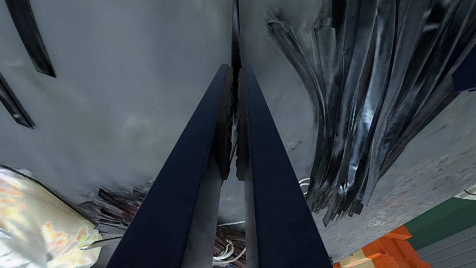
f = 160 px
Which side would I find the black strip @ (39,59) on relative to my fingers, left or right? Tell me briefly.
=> The black strip @ (39,59) lies to the gripper's left.
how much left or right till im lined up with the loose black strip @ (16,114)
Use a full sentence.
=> Centering the tool tip on the loose black strip @ (16,114) calls for a sideways translation of 5.9in to the left.
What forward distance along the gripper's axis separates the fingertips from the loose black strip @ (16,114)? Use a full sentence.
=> Along the gripper's pointing direction, the loose black strip @ (16,114) lies ahead of the fingertips by 0.3in.
